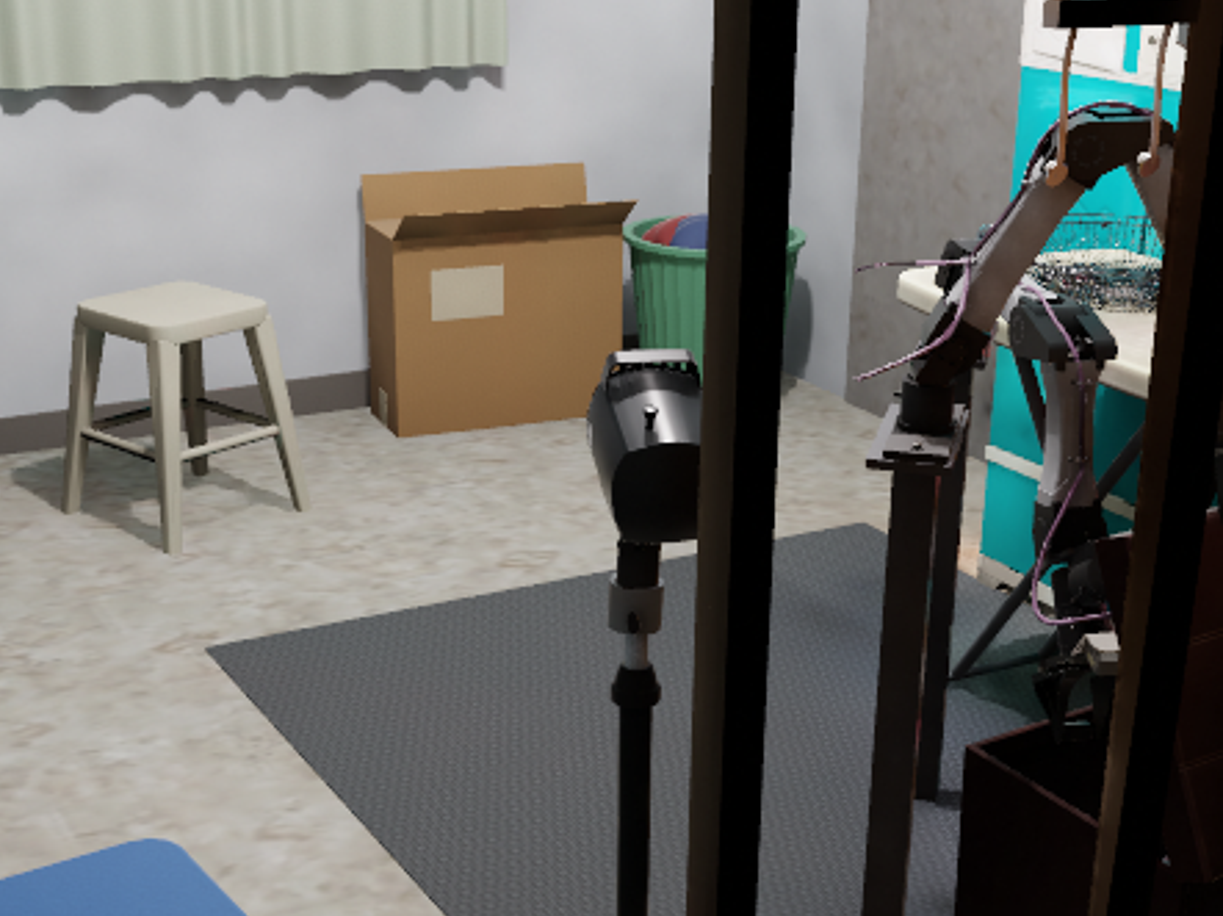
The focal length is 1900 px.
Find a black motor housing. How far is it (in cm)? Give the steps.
Pixel: (657, 438)
Edge pixels: (644, 348), (644, 633)
Span in the image = 633 - 348 = 285 px
Actual span ≈ 29.1 cm
Depth = focal length × actual span / span in the image = 1900 × 29.1 / 285 = 194.0 cm
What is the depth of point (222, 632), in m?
3.421
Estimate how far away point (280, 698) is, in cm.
316.5
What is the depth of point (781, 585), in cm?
370.9
